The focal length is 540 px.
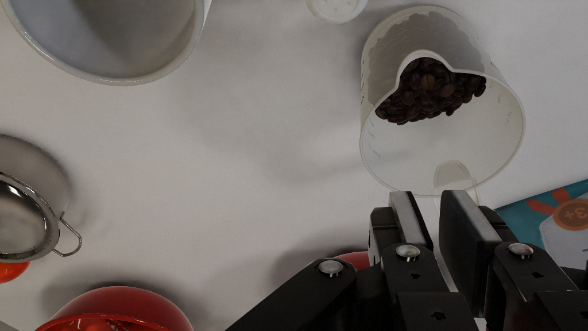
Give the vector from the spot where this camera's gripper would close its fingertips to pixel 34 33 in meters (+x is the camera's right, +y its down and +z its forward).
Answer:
(-0.151, -0.073, 0.059)

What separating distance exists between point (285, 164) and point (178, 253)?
14.3cm

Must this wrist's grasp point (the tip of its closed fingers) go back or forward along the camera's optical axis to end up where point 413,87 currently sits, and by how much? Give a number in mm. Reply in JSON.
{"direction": "forward", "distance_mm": 127}

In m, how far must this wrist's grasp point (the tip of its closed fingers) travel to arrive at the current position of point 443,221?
0.007

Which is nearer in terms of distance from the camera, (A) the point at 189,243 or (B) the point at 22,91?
(B) the point at 22,91

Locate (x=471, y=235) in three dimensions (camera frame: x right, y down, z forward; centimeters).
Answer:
(4.5, 1.8, 13.5)

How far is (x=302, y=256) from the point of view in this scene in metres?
0.471

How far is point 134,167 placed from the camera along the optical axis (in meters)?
0.405

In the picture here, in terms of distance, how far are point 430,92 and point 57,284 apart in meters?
0.392

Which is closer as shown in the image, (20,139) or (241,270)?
(20,139)

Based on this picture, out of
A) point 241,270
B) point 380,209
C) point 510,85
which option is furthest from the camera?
point 241,270

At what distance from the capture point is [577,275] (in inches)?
4.78

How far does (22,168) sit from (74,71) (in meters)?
0.171

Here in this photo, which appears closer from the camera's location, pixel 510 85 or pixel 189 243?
pixel 510 85

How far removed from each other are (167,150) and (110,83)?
0.515 feet

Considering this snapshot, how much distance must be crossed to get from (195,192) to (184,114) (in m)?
0.076

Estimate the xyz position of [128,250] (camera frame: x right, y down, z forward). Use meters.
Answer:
(-0.146, 0.075, 0.471)

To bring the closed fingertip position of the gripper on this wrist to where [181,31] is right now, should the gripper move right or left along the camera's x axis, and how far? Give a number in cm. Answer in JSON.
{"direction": "left", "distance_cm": 9.5}

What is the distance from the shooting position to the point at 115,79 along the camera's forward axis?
0.239 meters

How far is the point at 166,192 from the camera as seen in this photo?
42.2 centimetres

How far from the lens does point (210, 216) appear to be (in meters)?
0.439

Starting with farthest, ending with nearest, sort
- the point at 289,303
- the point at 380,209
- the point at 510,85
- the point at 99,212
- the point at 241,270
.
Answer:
1. the point at 241,270
2. the point at 99,212
3. the point at 510,85
4. the point at 380,209
5. the point at 289,303

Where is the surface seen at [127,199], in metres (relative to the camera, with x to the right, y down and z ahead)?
(-0.133, 0.027, 0.428)

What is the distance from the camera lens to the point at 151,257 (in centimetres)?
47.6

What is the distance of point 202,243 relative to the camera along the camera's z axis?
18.21 inches

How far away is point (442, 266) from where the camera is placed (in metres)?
0.476

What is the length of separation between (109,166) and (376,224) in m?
0.303
